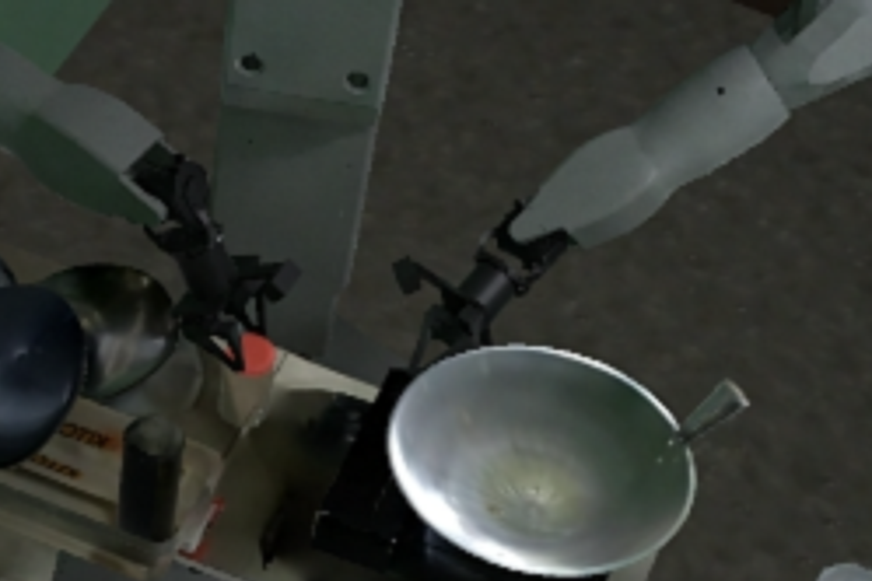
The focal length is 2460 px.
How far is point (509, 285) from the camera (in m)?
2.827
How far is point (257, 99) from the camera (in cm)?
279.1
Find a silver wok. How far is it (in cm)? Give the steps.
Position in the image: (520, 481)
Opposite edges: (389, 434), (696, 487)
Apparent size = √((696 − 389)² + (487 − 434)²) = 312 px
Physical size ≈ 33.6 cm
Depth = focal length × physical size / apparent size = 2460 × 33.6 / 312 = 264.9 cm
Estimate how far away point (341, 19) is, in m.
2.653
